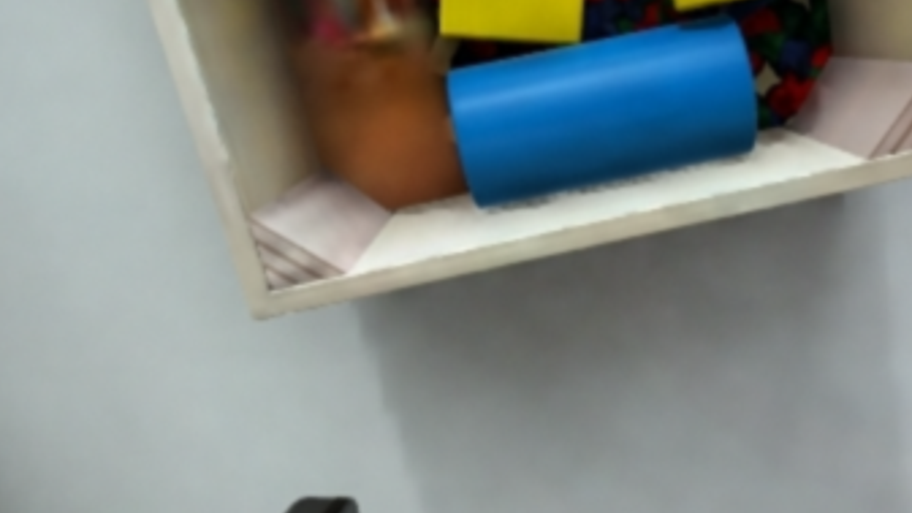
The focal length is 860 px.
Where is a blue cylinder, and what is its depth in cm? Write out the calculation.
Location: (701, 66)
Edges: (456, 141), (754, 80)
Size in the image = √((754 - 456)² + (141 - 80)²) = 304 px
True size ≈ 6.0 cm
Depth = focal length × true size / size in the image = 860 × 6.0 / 304 = 17.0 cm
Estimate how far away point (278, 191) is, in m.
0.17
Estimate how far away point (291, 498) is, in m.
0.23
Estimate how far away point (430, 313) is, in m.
0.22
